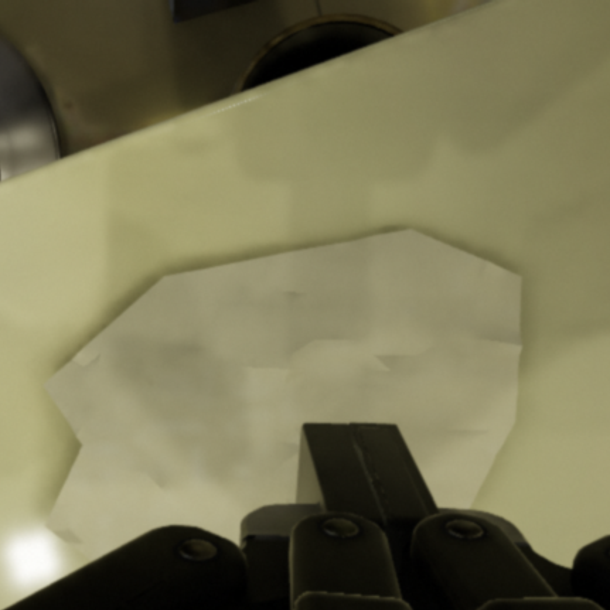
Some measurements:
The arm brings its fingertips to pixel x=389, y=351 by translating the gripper 1.4 centimeters to the right, 1.0 centimeters up and 4.0 centimeters forward.
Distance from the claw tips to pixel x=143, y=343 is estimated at 5.5 centimeters.
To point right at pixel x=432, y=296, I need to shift 2.3 centimeters to the right and 2.0 centimeters up.
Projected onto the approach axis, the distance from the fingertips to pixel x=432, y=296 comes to 4.5 centimeters.
